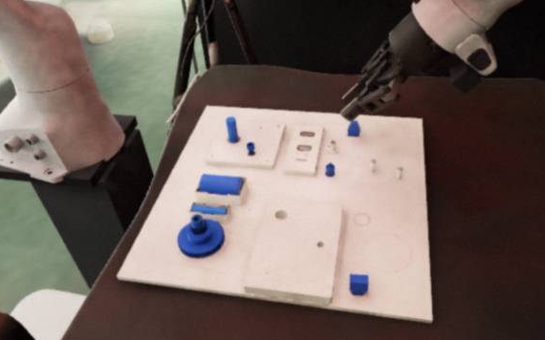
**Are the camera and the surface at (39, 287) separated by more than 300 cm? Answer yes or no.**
no

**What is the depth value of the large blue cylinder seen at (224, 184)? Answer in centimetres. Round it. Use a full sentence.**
The large blue cylinder seen at (224, 184) appears at a camera distance of 67 cm.

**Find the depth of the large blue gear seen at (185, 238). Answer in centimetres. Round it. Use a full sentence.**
The picture puts the large blue gear seen at (185, 238) at a depth of 63 cm.

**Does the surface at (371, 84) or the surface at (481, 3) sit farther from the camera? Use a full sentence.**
In this photo, of the surface at (371, 84) and the surface at (481, 3), the more distant one is the surface at (371, 84).

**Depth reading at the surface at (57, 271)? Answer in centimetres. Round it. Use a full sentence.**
Looking through the camera, the surface at (57, 271) is about 155 cm away.

